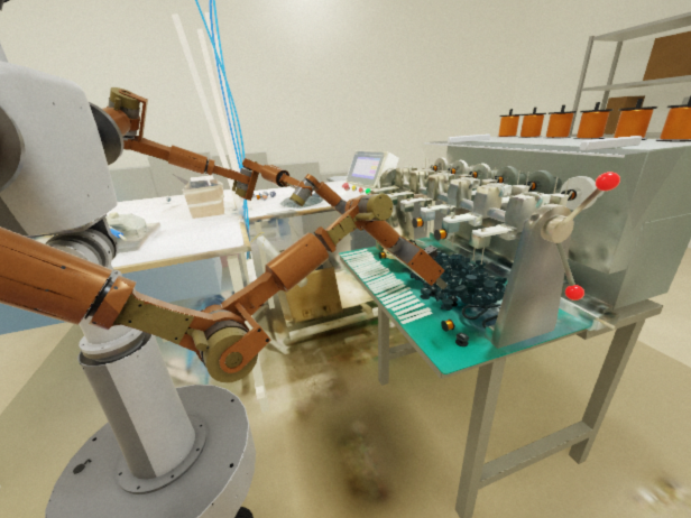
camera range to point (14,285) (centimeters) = 28.0
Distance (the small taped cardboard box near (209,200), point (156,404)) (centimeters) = 97.3
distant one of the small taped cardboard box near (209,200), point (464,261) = small taped cardboard box near (209,200)
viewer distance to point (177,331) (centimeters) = 37.2
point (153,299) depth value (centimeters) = 37.0
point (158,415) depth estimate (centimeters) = 82.7
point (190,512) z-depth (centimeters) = 79.3
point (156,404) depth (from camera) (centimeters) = 81.7
